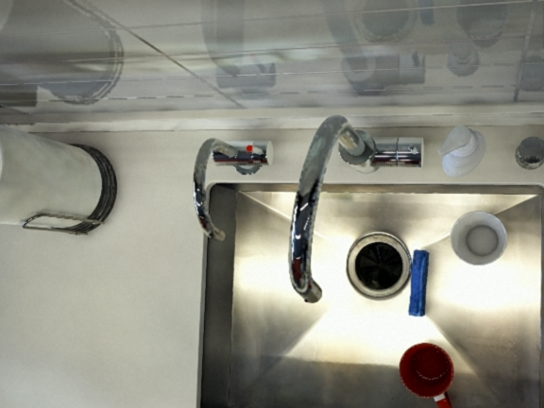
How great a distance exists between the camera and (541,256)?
1.245 metres

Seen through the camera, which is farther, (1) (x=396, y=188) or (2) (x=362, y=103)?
(1) (x=396, y=188)

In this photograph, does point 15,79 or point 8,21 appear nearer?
point 8,21

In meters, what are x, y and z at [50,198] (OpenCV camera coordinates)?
(-0.348, -0.008, 1.121)

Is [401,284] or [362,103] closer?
[362,103]

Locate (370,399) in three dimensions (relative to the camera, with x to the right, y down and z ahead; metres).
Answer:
(0.179, 0.355, 1.308)

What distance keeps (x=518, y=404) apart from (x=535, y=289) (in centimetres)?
19.9

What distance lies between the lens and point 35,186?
42.24 inches

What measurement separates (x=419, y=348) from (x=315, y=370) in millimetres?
204

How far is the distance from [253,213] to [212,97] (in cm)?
38.5

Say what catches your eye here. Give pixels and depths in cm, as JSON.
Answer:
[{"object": "large chrome faucet spout", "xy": [339, 130], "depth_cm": 86.0}, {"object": "mug", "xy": [422, 370], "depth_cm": 128.3}, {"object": "paper cup", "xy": [468, 233], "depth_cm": 127.9}, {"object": "small chrome faucet gooseneck", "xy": [201, 178], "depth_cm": 100.5}]

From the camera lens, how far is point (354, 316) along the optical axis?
1.336 meters

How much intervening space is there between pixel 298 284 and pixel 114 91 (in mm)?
411

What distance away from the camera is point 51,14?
0.708m

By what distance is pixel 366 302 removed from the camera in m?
1.333

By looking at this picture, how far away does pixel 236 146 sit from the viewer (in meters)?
1.153

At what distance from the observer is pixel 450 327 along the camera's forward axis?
1285 millimetres

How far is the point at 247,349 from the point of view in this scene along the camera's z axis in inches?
54.28
